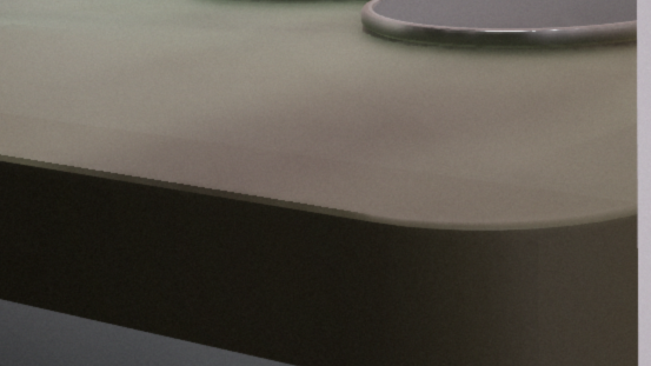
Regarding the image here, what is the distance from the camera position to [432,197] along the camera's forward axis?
1.444 feet

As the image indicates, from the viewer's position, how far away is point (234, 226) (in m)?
0.450

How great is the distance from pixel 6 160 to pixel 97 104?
6.2cm

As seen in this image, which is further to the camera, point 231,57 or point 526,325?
point 231,57

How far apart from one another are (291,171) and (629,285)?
0.084 metres

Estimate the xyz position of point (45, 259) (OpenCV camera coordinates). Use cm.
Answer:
(-6.5, 1.8, 49.0)

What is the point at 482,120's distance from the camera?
20.18 inches

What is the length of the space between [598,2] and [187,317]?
0.235 m

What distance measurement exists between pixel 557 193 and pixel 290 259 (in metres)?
0.057

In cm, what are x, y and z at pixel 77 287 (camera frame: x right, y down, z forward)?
(-5.7, 2.4, 48.5)

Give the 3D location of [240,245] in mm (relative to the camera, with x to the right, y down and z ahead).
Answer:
(-18, 13, 450)

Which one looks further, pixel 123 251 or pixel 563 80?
pixel 563 80

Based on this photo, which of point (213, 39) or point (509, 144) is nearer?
point (509, 144)

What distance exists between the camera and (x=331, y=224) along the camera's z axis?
0.432 metres

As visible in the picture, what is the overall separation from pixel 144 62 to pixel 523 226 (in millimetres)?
216

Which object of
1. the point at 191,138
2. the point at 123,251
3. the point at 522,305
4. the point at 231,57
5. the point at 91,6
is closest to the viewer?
the point at 522,305

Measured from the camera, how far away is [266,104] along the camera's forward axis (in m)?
0.543

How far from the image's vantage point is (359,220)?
1.404 ft

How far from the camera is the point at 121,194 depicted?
0.470 metres

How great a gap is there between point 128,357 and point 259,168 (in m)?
2.174

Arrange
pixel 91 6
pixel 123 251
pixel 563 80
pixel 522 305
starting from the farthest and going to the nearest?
pixel 91 6 → pixel 563 80 → pixel 123 251 → pixel 522 305

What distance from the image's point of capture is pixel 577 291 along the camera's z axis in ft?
1.377

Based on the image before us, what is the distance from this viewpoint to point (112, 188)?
471 millimetres
